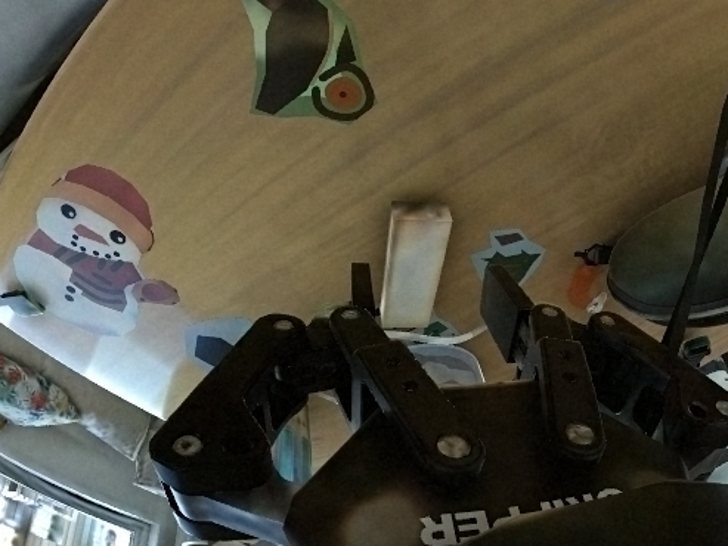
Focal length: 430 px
Input: Depth-wise, which is further back, the point at (313, 334) or the point at (110, 208)?
A) the point at (110, 208)
B) the point at (313, 334)
Output: A) the point at (110, 208)
Input: Find the distance between the whitish block @ (402, 301) and the camera.
A) 0.102 m
B) 0.223 m
Output: B) 0.223 m
Input: At what distance from the camera does the point at (204, 160) appear?
A) 0.176 m
B) 0.083 m
Output: A) 0.176 m
Input: what depth is the point at (210, 182) at
A) 0.576 m
B) 0.185 m
C) 0.326 m
Output: B) 0.185 m
